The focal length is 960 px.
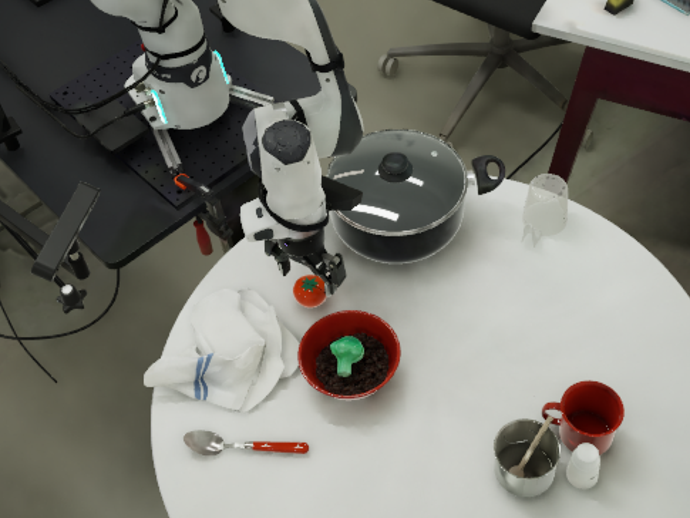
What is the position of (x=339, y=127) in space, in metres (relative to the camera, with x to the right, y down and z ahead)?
(-0.009, -0.197, 1.429)

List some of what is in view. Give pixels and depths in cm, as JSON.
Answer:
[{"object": "white towel", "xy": [236, 376], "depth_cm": 153.9}, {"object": "black pot", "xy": [393, 252], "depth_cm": 163.0}]

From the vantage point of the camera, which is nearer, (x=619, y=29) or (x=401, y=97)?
(x=619, y=29)

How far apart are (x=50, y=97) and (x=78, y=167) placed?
0.226 metres

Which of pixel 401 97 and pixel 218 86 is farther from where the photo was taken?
pixel 401 97

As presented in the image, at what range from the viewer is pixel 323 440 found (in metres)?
1.490

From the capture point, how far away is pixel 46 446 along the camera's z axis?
237.9 centimetres

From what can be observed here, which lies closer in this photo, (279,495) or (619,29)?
(279,495)

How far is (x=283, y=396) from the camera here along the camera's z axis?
1544mm

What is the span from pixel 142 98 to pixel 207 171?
21.3cm

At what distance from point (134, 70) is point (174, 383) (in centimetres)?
63.6

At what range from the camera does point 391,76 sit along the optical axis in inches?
122.39

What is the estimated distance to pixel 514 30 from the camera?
8.234 ft

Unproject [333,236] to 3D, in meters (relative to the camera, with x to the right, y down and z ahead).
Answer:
(-0.021, -0.040, 1.738)

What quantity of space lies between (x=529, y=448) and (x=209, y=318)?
22.33 inches

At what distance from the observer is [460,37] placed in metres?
3.200

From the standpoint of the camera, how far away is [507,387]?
152.1cm

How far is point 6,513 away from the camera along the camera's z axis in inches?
89.76
